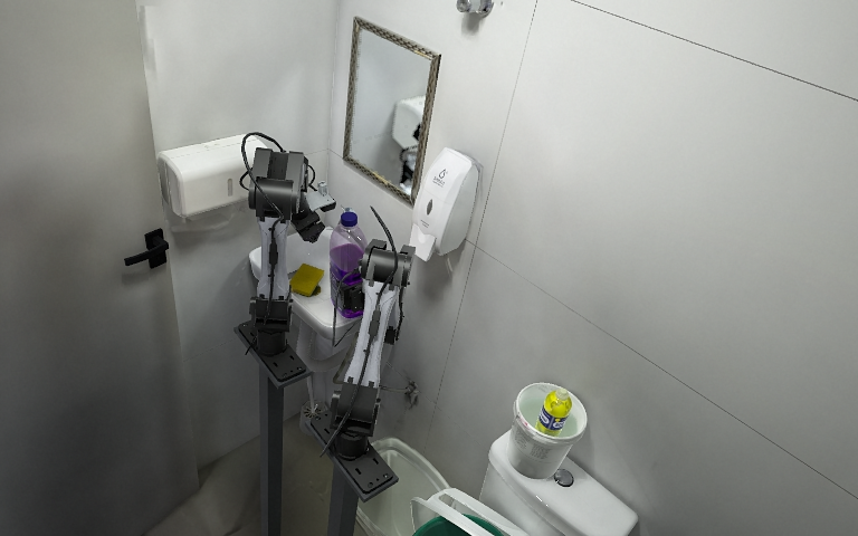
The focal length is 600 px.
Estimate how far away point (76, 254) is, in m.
1.287
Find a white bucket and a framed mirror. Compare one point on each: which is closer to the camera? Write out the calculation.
White bucket: pixel (534, 462), depth ≈ 137.7 cm
Framed mirror: pixel (385, 136), depth ≈ 158.2 cm
Comparison: 137.7 < 158.2
Answer: white bucket
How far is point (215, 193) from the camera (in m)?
1.438
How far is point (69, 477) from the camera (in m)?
1.565
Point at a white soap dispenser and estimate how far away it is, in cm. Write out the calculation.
Position in the image: (440, 219)
Edge pixels: (435, 237), (458, 152)
Span in the image = sqrt((458 - 435)^2 + (237 - 152)^2) = 88 px
Real span ≈ 20.4 cm
Distance = focal length * real span / span in the image = 600 * 20.4 / 88 = 139.1 cm
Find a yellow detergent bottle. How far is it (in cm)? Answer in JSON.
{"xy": [558, 414], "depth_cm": 133.2}
